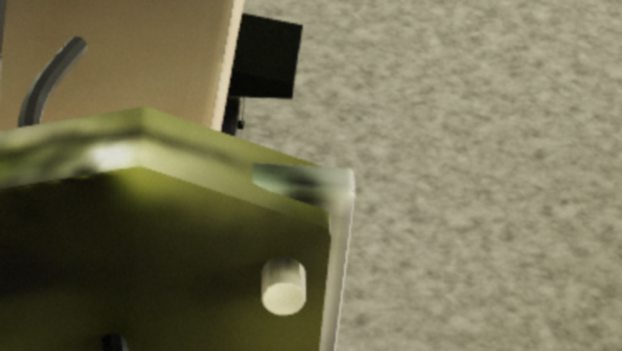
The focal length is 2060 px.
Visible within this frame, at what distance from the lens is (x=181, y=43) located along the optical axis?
41.9 cm

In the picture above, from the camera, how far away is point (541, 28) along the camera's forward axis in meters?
1.723

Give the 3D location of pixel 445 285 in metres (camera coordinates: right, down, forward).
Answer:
(0.095, 0.078, 1.459)

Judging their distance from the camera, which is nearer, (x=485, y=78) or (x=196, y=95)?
(x=196, y=95)

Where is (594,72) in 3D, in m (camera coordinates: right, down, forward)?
(0.229, -0.083, 1.681)

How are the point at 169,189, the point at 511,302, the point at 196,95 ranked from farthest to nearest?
the point at 511,302 > the point at 196,95 > the point at 169,189

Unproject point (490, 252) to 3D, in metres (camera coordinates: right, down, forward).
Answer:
(0.129, 0.055, 1.492)

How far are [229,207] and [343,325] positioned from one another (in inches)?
45.25

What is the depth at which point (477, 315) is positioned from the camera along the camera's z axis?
143.7 centimetres

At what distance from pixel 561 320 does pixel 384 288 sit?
125 millimetres

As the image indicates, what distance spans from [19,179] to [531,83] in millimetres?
1410

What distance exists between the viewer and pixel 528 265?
1484 millimetres

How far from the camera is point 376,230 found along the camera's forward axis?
149.9 centimetres

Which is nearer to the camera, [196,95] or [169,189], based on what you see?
[169,189]

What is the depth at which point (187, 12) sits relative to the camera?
428 millimetres

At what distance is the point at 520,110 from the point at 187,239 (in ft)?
4.492

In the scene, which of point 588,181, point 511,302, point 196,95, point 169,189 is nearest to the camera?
point 169,189

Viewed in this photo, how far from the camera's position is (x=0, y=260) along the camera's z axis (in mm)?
277

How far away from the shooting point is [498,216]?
60.05 inches

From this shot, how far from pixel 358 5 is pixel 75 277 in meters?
1.456

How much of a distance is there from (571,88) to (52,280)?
4.608 feet

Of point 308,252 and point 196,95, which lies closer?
point 308,252

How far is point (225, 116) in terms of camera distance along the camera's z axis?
152.9 cm
